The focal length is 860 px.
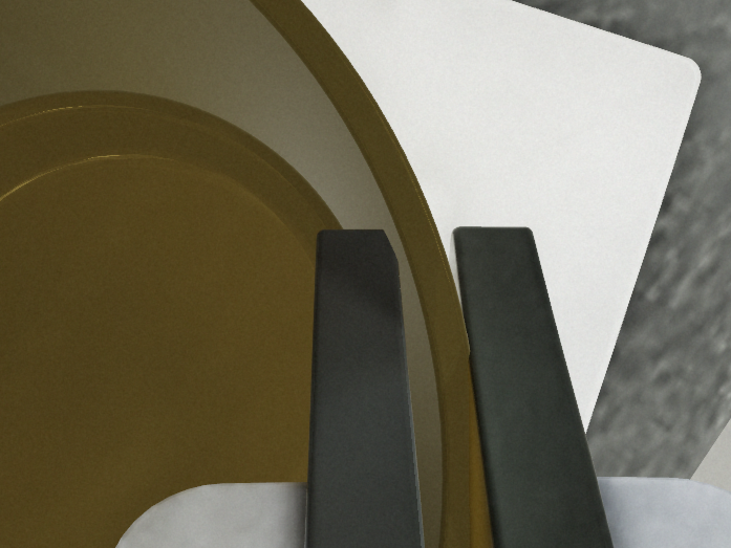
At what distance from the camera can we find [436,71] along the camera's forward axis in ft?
0.580

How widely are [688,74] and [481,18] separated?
4.3 centimetres

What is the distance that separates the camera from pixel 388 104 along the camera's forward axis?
17.9cm

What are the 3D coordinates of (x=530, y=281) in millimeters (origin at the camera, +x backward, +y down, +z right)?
(-70, 1, 13)

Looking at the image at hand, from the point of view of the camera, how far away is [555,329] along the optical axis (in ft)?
0.215

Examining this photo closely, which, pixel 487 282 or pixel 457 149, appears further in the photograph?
pixel 457 149

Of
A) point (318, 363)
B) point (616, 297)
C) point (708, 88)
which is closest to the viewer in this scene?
point (318, 363)

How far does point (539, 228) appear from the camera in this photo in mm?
176

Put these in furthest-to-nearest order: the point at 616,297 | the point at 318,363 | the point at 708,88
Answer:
1. the point at 708,88
2. the point at 616,297
3. the point at 318,363

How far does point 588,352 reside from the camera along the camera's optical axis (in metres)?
0.170

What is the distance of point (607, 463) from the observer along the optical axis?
188mm

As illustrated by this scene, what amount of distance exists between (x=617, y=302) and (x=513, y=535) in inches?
4.99

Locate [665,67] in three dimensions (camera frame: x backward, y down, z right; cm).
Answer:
(-17.4, -4.1, 6.0)

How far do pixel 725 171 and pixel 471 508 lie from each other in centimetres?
15.4

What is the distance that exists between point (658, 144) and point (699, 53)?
0.035 meters

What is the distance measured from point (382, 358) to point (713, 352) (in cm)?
14.8

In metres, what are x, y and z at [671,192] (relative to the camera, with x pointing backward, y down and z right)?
(-0.192, -0.018, 0.068)

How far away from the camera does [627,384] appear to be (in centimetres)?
18.9

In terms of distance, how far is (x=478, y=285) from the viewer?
70 millimetres

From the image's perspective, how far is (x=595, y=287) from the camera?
17.2 centimetres

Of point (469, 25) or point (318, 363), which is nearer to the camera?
point (318, 363)

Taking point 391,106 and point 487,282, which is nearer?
point 487,282

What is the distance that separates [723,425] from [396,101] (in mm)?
100
